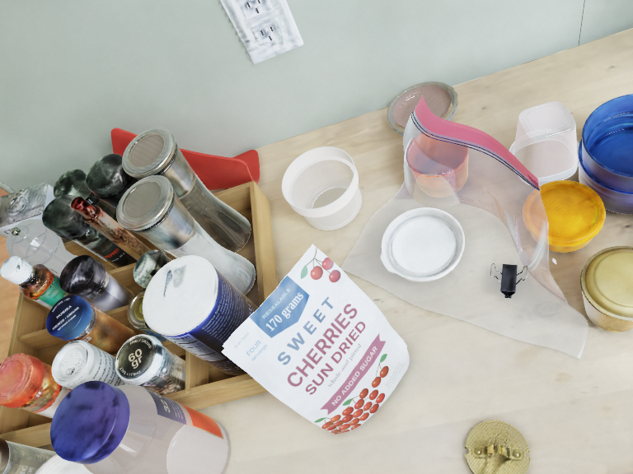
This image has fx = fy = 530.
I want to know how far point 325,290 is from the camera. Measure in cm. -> about 48.2 cm
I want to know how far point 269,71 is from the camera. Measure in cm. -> about 68.4 cm
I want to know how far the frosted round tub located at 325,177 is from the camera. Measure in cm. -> about 70.6 cm
